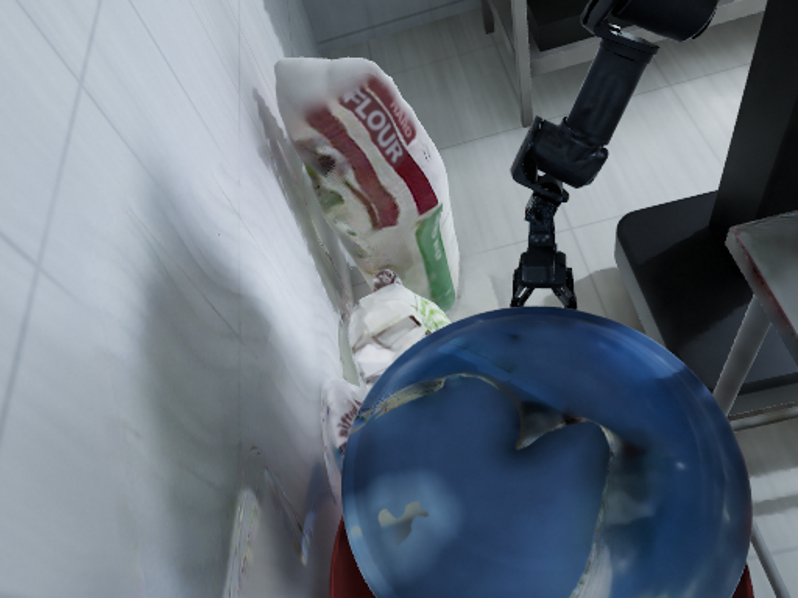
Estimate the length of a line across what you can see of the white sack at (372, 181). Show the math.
Real size: about 31.9 cm
Edges: (319, 205), (437, 152)
Size in pixels = sqrt((437 - 319)^2 + (205 - 152)^2) = 129 px
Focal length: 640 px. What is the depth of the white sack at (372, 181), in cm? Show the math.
Depth = focal length * real size / size in pixels = 640 * 31.9 / 129 = 158.3 cm
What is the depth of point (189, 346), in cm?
77.8
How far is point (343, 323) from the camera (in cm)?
176.4
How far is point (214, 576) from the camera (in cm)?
69.5
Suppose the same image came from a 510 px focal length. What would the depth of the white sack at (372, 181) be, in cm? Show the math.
Depth = focal length * real size / size in pixels = 510 * 31.9 / 129 = 126.1 cm
